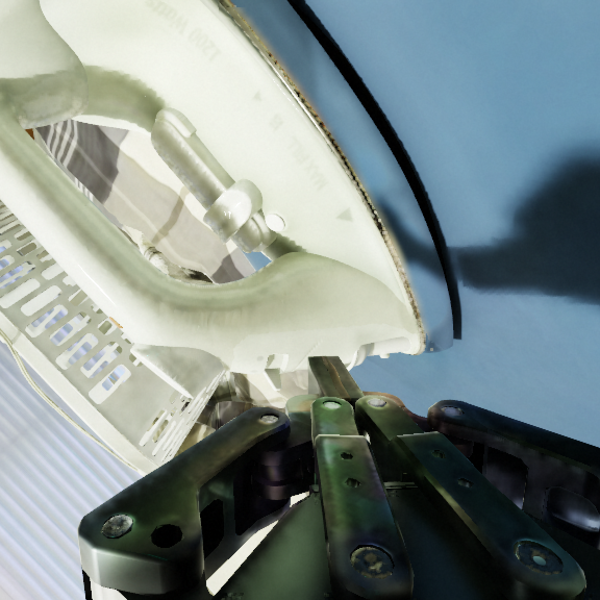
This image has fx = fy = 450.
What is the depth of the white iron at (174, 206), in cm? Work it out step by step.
Actual size ≈ 13.6 cm
Opposite edges: (81, 289), (344, 56)
Size in the image = √((344 - 81)² + (289 - 56)²) = 351 px
Distance = focal length × actual size / size in the image = 450 × 13.6 / 351 = 17.4 cm
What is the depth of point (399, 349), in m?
0.213
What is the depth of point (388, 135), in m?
0.178
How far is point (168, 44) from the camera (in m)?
0.170
